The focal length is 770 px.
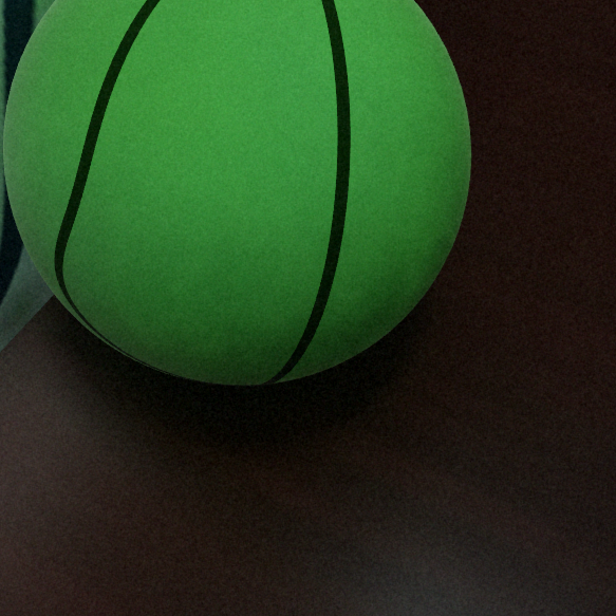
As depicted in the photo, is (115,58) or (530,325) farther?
(530,325)

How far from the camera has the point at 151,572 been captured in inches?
9.28

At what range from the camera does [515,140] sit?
0.328 metres

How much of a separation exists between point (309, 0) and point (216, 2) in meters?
0.021

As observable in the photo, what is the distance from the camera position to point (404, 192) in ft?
0.608

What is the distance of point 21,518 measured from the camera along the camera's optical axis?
246mm

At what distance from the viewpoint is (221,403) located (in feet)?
0.872

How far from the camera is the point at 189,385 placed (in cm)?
27.0

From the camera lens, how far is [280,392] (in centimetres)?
26.7

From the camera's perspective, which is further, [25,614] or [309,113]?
[25,614]

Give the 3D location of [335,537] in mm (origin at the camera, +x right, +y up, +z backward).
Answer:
(8, -71, -239)

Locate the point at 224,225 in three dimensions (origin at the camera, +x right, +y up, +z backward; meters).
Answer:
(-0.019, 0.018, -0.173)

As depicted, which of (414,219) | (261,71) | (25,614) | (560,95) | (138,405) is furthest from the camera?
(560,95)

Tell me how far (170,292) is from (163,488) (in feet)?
0.304

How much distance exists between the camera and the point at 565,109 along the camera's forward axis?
13.25 inches

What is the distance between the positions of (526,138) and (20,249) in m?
0.209

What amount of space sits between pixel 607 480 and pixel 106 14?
0.199 metres

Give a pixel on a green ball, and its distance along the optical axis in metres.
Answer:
(218, 162), 0.169 metres
